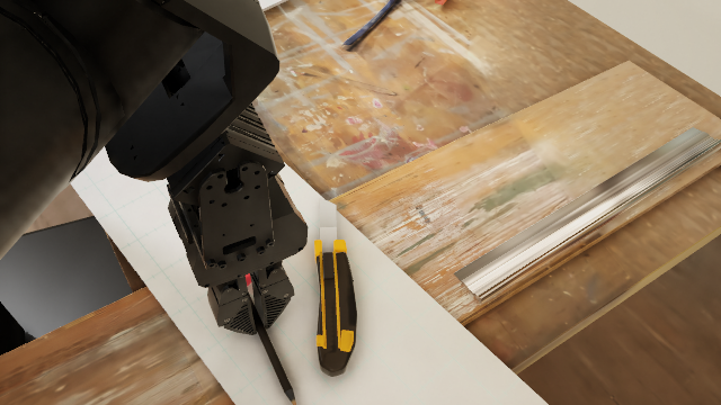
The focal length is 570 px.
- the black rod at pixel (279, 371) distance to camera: 19.1 inches
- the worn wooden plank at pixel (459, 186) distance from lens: 25.7 inches
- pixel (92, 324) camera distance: 20.6 inches
